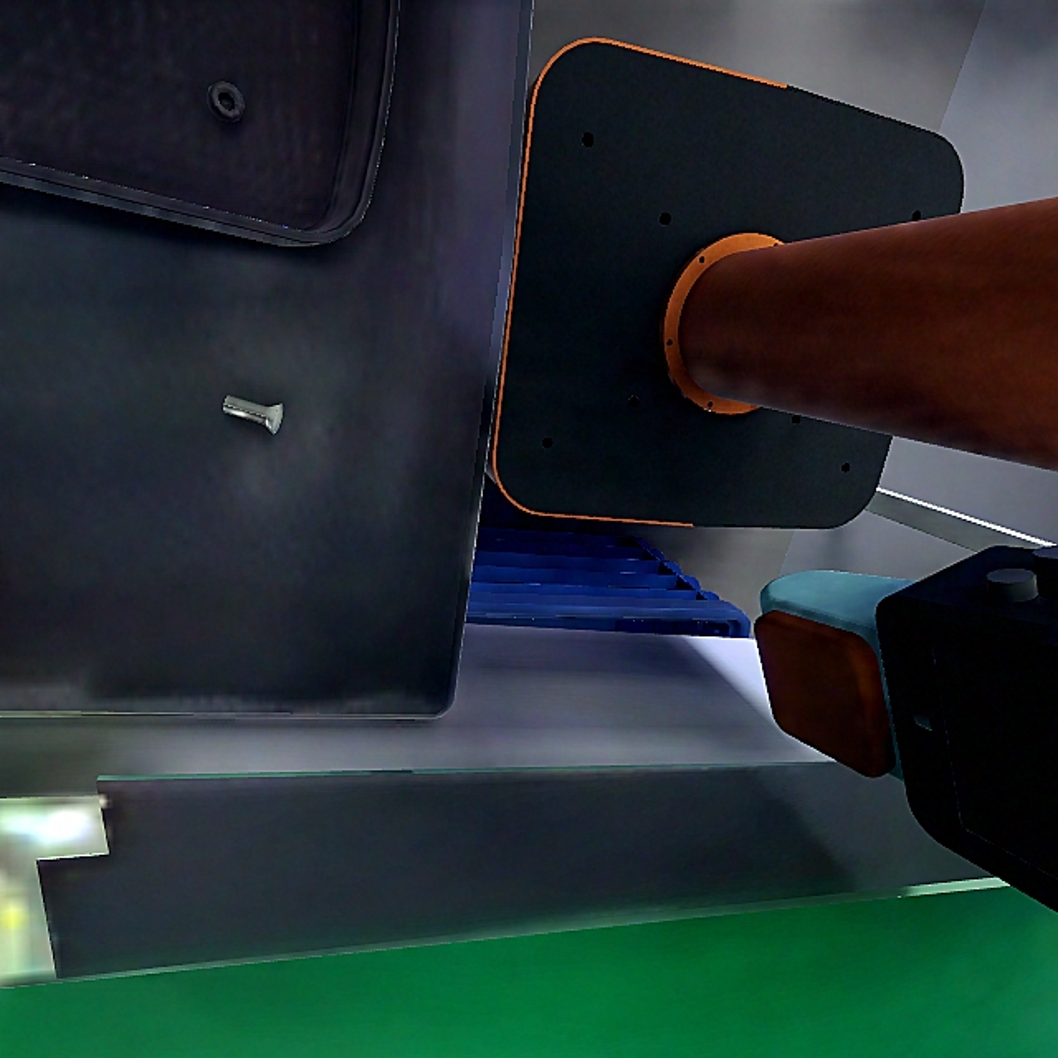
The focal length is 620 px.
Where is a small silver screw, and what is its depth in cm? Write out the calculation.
Position in the image: (238, 409)
Opposite edges: (223, 410), (280, 419)
Size in the image = sqrt((280 - 223)^2 + (419 - 410)^2) = 58 px
Real size: about 1.2 cm
Distance = focal length * real size / size in the image = 620 * 1.2 / 58 = 12.8 cm
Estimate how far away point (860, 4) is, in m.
0.881
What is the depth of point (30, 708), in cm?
14.8
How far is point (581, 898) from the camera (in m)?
0.183
